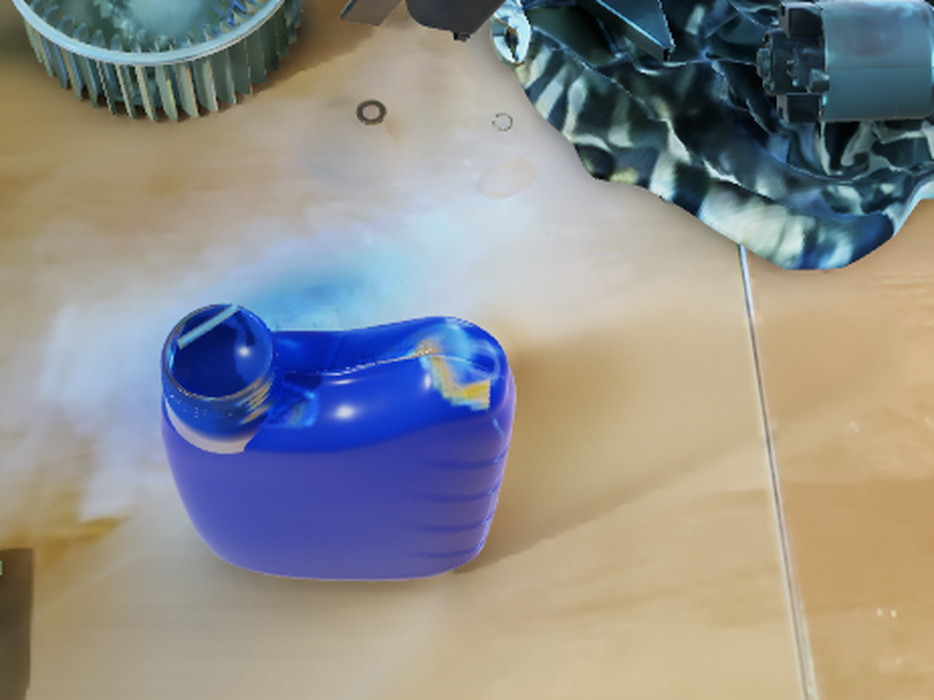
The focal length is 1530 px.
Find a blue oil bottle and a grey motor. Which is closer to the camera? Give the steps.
Blue oil bottle: pixel (392, 428), depth ≈ 54.9 cm
Grey motor: pixel (848, 83), depth ≈ 81.4 cm
Depths: 54.9 < 81.4
Closer: blue oil bottle
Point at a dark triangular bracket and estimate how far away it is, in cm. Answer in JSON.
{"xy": [614, 1], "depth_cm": 86.8}
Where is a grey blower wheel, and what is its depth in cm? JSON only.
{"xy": [115, 19], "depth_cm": 80.9}
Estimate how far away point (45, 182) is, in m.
0.79
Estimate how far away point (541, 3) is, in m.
0.88
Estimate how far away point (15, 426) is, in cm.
72.0
